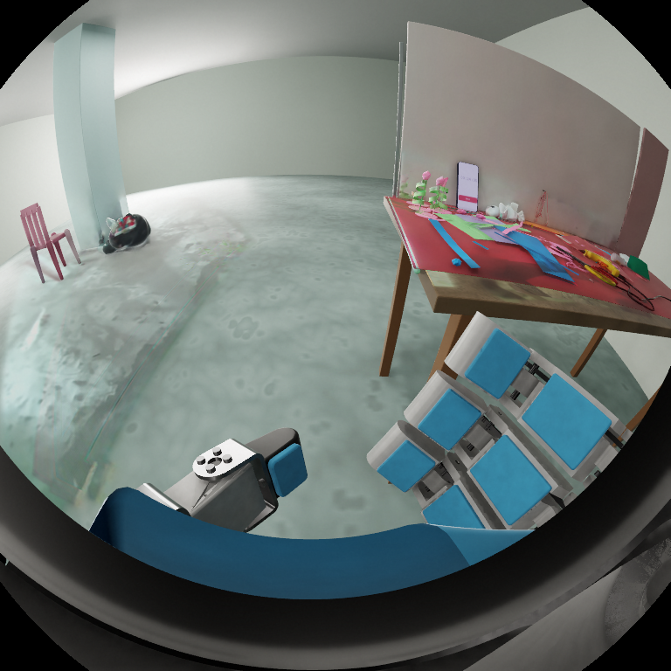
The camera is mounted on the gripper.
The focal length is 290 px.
Query: does the point at (397, 194) sit closer to the lens than the green paper sheet @ (466, 226) does
Result: no
Query: hey which is further back, the point at (219, 453) or the point at (286, 591)
Result: point at (219, 453)
Query: Work out how far the point at (411, 448) is from the camera's viewpoint. Measure in centimeters. Number only.
Result: 11.6
Query: Quick one: the point at (612, 208) nearer the lens than the point at (547, 370)?
Result: no
Query: Estimate, in the real 3D scene, the distance from the point at (547, 370) to the green paper sheet @ (466, 226). Measure in centimeters. Number only.
Result: 63.7
Query: Would the point at (466, 454) be more than 8.8 cm from the camera in this shot?
Result: yes
Query: how far between the point at (397, 194) and the point at (219, 453)
Measure in centimeters. Number only.
Result: 87.5
